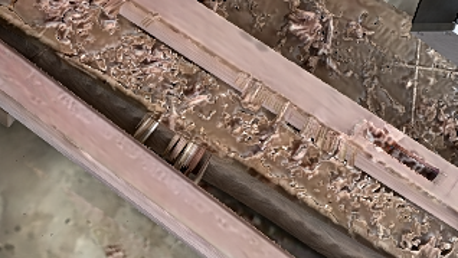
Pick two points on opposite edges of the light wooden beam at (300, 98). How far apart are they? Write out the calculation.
Real size: about 4.1 cm
Edges: (287, 120), (315, 76)
Size in the image = sqrt((315 - 287)^2 + (120 - 76)^2) = 52 px
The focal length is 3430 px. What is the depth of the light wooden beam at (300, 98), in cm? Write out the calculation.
Distance from the camera = focal length * real size / size in the image = 3430 * 4.1 / 52 = 270.4 cm
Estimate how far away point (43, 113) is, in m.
2.566
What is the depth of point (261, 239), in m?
2.550
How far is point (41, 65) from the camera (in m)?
2.616
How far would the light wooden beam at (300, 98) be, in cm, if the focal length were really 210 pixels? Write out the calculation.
Distance from the camera = focal length * real size / size in the image = 210 * 4.1 / 52 = 16.6 cm
